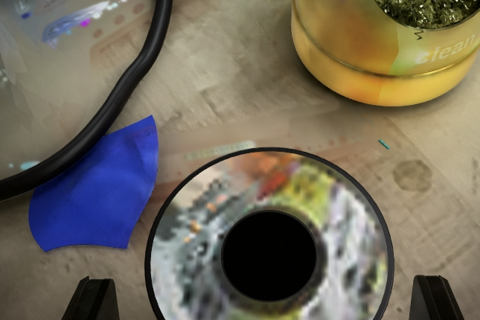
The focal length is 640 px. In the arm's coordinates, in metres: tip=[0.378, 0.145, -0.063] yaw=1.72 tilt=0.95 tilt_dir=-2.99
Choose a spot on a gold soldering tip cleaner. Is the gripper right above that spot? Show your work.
Gold soldering tip cleaner: pixel (438, 85)
Going straight down, the gripper lands at: (266, 312)
Offset right in the image ≈ 0.056 m
Offset up in the image ≈ 0.072 m
Image right, in the arm's axes = (cos(yaw), sin(yaw)) = (cos(1.72), sin(1.72)) = (-0.149, 0.989)
Image up, in the arm's axes = (-sin(yaw), cos(yaw)) = (-0.989, -0.149)
Move = offset right · image right + offset up · image up = 0.056 · (-0.149, 0.989) + 0.072 · (-0.989, -0.149) = (-0.080, 0.045) m
New position = tip + move = (0.378, 0.145) + (-0.080, 0.045) = (0.298, 0.190) m
Length of the move = √((-0.080)² + 0.045²) = 0.092 m
Lined up (within 0.02 m)? 0.092 ≥ 0.02, so no
